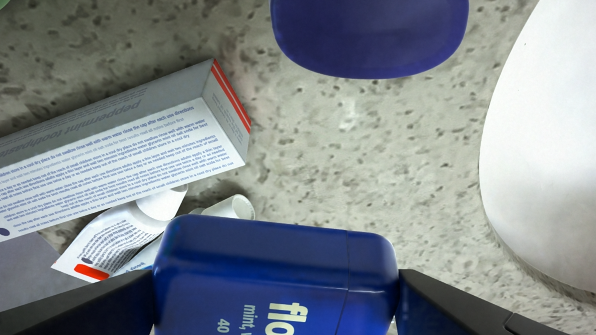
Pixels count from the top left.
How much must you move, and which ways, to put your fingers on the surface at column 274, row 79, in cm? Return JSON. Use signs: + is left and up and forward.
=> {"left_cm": 1.1, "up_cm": 2.7, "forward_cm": 11.1}
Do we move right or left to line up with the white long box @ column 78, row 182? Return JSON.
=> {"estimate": "left"}
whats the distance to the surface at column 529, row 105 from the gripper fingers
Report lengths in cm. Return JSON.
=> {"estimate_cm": 29.0}
